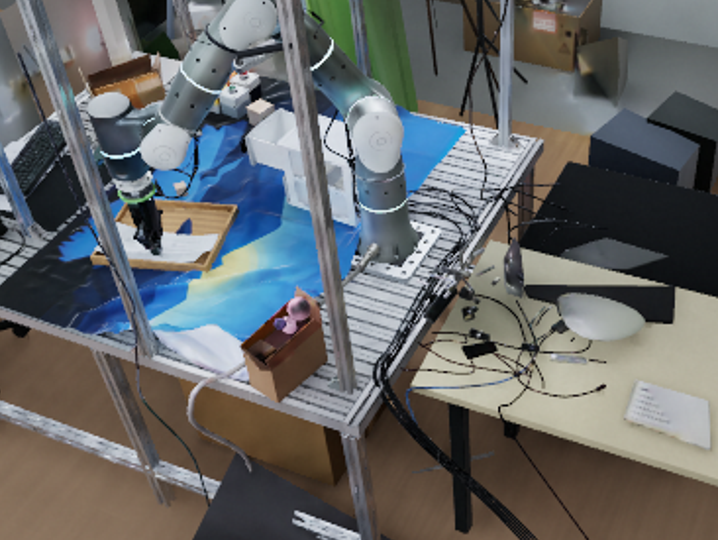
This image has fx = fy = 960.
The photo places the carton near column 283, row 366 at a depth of 7 ft.
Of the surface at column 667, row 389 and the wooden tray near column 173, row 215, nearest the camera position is the surface at column 667, row 389.
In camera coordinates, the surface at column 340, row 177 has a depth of 9 ft.
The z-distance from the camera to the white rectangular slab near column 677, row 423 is 7 ft.
